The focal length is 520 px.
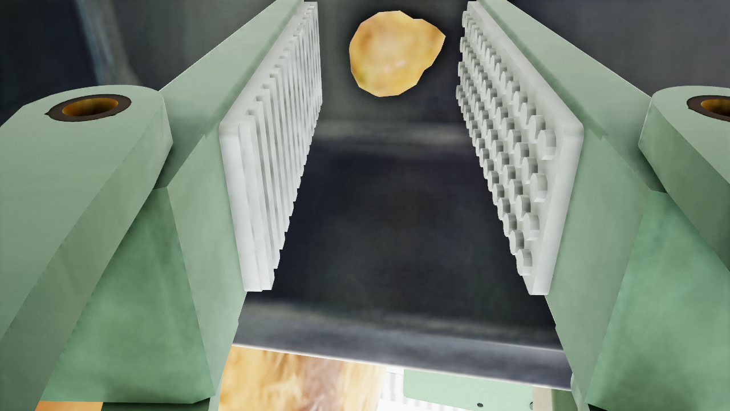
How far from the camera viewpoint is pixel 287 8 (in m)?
0.098

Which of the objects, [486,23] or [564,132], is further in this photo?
[486,23]

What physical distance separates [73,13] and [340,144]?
0.260 ft

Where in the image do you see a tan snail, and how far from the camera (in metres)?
(381,61), 0.115 metres

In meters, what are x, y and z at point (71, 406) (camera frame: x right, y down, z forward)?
(-0.265, 0.181, 0.474)

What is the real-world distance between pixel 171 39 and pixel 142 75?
16mm

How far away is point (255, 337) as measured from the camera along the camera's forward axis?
0.357ft

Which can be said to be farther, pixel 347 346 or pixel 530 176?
pixel 347 346

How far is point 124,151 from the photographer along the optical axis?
0.112ft

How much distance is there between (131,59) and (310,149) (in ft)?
0.194

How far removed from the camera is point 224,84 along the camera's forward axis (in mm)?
60

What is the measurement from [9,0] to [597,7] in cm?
13.8

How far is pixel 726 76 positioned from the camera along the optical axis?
11.7 cm

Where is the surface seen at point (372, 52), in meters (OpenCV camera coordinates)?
(0.002, -0.033, 0.115)

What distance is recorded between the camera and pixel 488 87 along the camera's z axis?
8.4 cm

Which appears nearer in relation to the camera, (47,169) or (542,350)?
(47,169)

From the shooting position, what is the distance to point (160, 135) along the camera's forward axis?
0.135 feet

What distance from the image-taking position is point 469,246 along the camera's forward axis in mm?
110
